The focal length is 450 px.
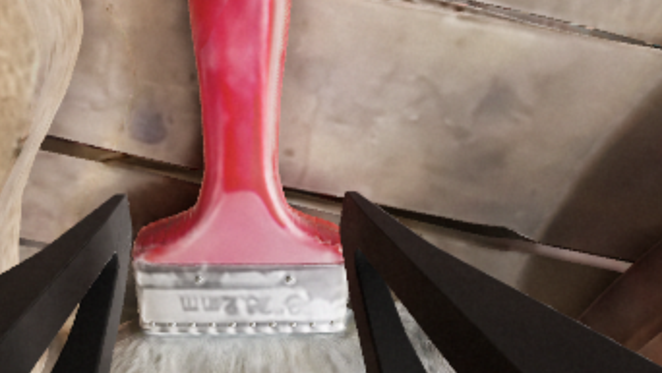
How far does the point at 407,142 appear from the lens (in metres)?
0.152

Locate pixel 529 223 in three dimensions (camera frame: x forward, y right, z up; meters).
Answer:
(0.182, 0.066, -0.010)

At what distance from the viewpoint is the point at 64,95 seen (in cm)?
11.9

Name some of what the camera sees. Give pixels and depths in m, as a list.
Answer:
- red handled brush [190,368]: 0.164 m

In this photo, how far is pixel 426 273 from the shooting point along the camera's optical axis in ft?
0.259

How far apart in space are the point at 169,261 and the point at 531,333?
0.351 ft

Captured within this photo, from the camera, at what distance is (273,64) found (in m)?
0.115

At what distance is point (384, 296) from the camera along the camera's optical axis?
0.110 metres

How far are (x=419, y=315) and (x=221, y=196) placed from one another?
7.1 centimetres

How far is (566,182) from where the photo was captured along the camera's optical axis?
0.175 m

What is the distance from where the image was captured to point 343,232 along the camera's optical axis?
12.2cm

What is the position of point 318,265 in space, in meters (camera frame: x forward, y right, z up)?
(0.150, -0.007, -0.024)

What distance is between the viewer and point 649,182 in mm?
182
